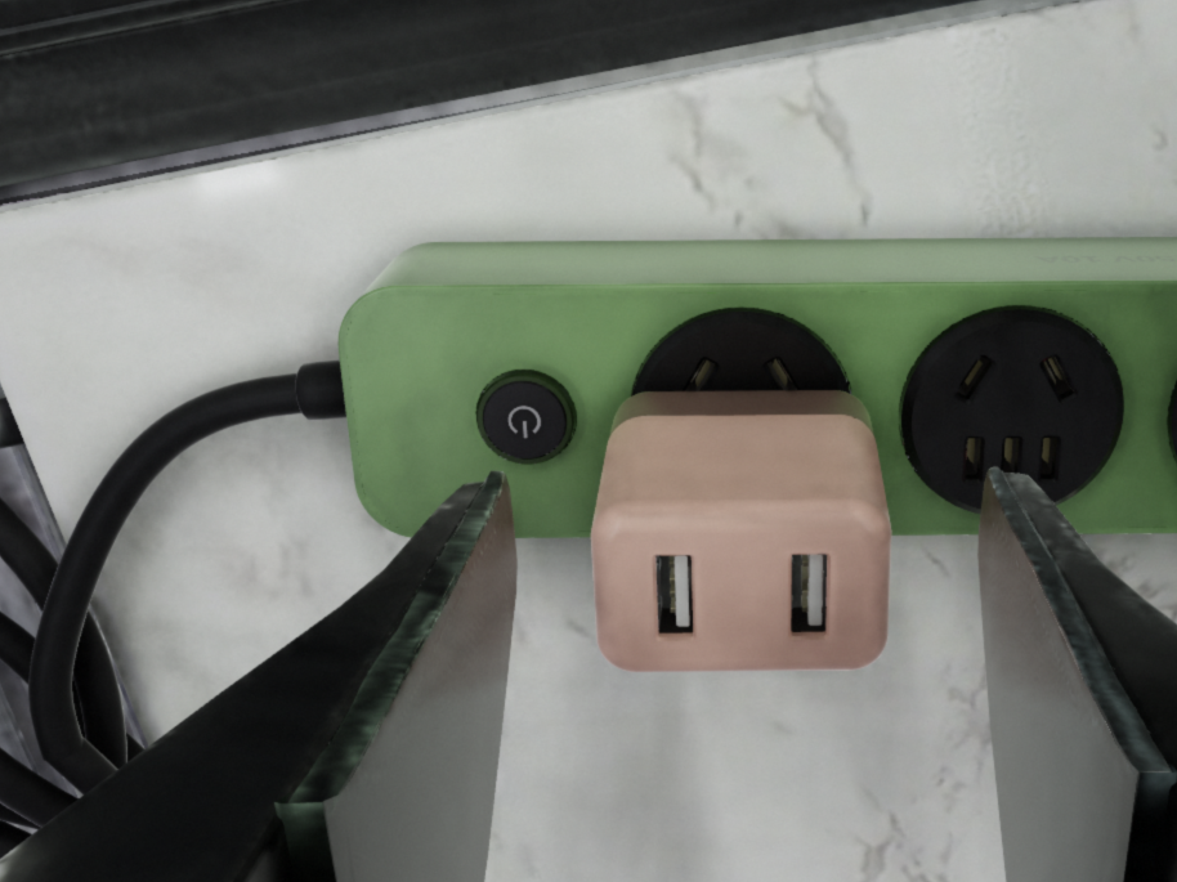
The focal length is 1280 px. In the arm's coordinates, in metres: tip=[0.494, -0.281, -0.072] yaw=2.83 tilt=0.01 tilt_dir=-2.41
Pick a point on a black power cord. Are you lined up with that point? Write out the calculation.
Black power cord: pixel (189, 428)
Where the gripper would land: (749, 569)
Gap right in the image: about -0.100 m
Gap up in the image: about -0.004 m
Image right, in the arm's axes = (cos(yaw), sin(yaw)) = (cos(2.83), sin(2.83)) = (-0.952, 0.307)
Image up, in the arm's axes = (-sin(yaw), cos(yaw)) = (-0.307, -0.952)
Move = gap right * image right + gap up * image up = -0.100 * (-0.952, 0.307) + (-0.004) * (-0.307, -0.952) = (0.096, -0.027) m
New position = tip + move = (0.494, -0.281) + (0.096, -0.027) = (0.590, -0.308) m
Distance to move = sqrt(0.096^2 + (-0.027)^2) = 0.100 m
Lined up (within 0.02 m)? 0.100 >= 0.02, so no
